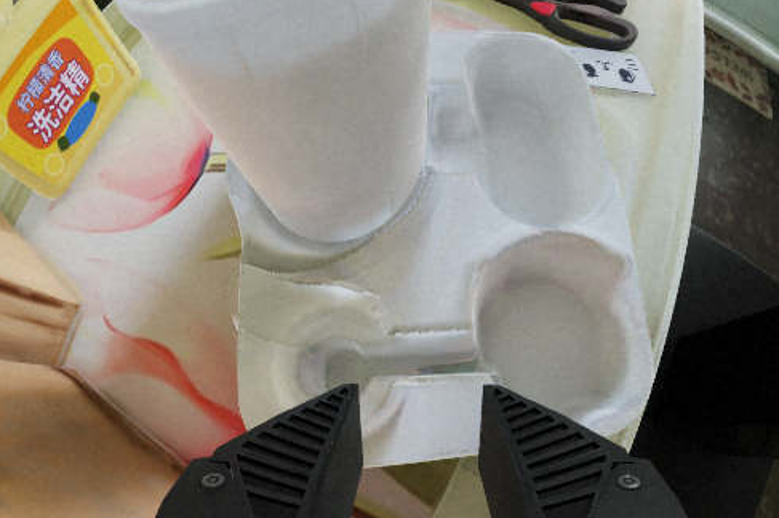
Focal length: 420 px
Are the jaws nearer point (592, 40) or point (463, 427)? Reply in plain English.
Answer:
In the comparison of point (592, 40) and point (463, 427), the gripper's nearest is point (463, 427).
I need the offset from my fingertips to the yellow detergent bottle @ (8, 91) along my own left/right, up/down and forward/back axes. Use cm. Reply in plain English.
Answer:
The gripper-frame move from the fingertips to the yellow detergent bottle @ (8, 91) is 25.7 cm left, 15.2 cm up and 6.6 cm forward.
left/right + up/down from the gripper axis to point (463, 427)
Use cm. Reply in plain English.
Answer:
The in-plane displacement from the gripper axis to point (463, 427) amounts to 1.7 cm right and 2.3 cm down.
